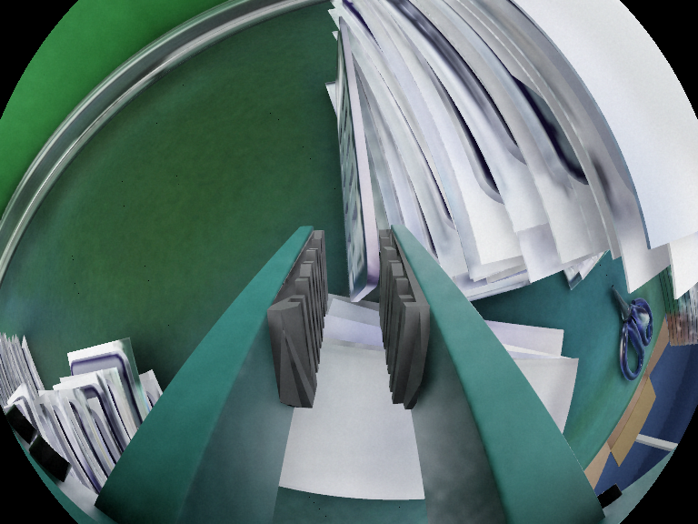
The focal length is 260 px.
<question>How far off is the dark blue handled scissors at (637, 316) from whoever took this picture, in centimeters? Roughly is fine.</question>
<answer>14 cm</answer>
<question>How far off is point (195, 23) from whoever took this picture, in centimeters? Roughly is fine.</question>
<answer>17 cm</answer>
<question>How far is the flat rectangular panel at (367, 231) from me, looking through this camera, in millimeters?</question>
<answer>74 mm</answer>
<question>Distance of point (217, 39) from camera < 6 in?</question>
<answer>No</answer>
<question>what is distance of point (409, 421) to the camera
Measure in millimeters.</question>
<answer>107 mm</answer>
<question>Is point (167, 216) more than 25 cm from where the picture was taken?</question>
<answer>No</answer>
